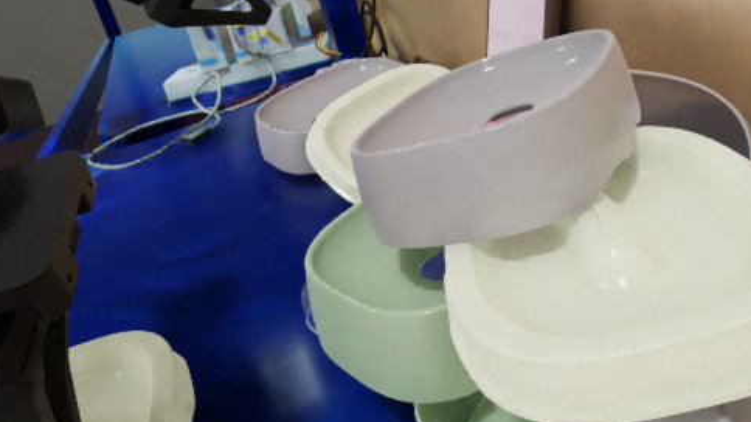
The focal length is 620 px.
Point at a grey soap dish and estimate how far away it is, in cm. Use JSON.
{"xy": [537, 182], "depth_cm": 18.3}
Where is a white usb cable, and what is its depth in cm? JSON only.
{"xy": [191, 138], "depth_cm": 63.1}
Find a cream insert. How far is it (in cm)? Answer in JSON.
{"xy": [680, 241], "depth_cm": 17.5}
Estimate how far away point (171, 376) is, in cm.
23.6
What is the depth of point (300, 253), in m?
0.383
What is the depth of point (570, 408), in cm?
13.0
